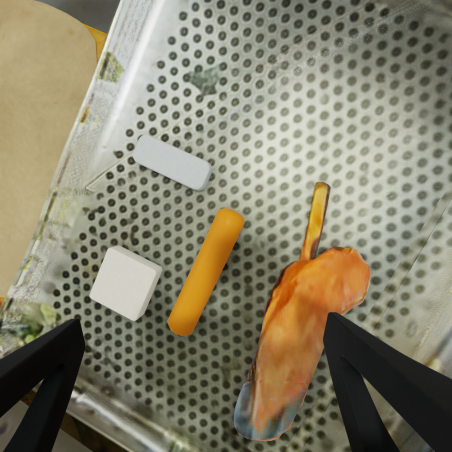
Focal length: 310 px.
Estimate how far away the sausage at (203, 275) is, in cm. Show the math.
Real span ≈ 9.6 cm
Edge pixels: (176, 334), (234, 210)
Apparent span = sqrt((234 - 176)^2 + (334 - 210)^2) = 137 px
Depth = focal length * real span / apparent span = 310 * 9.6 / 137 = 21.7 cm
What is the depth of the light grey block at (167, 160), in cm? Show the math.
Real span ≈ 5.9 cm
Edge pixels: (136, 146), (209, 179)
Apparent span = sqrt((209 - 136)^2 + (179 - 146)^2) = 80 px
Depth = focal length * real span / apparent span = 310 * 5.9 / 80 = 22.9 cm
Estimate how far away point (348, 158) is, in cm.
20.8
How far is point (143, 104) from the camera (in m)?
0.23
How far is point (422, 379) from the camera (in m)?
0.07
